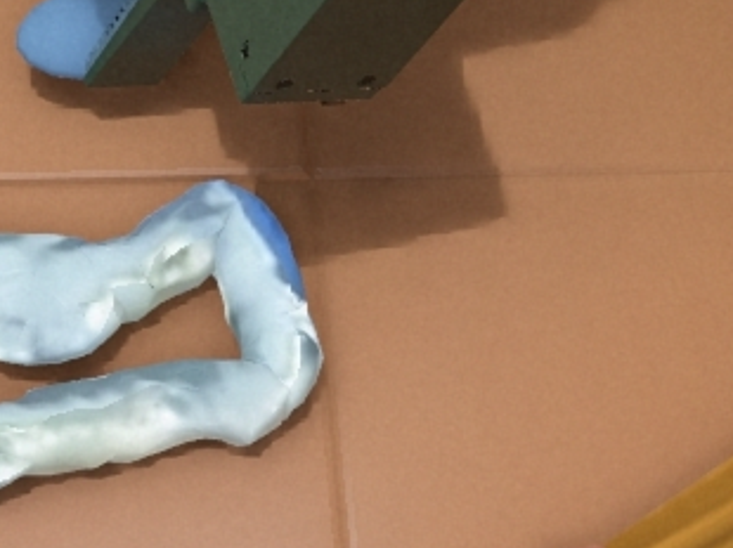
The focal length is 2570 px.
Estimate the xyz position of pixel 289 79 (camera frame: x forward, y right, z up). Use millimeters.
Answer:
(676, -20, 51)

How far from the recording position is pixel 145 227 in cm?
77.0

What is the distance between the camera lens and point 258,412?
74.7 centimetres

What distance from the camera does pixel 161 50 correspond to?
30.27 inches

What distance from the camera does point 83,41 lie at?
2.551ft

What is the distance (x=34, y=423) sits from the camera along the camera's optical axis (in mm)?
732

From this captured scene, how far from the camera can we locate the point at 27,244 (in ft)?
2.484

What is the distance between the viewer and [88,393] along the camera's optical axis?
2.433 ft

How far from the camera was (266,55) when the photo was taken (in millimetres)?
668

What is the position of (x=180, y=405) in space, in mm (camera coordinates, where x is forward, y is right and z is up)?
(745, -54, -38)

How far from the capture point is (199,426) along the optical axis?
2.451 feet
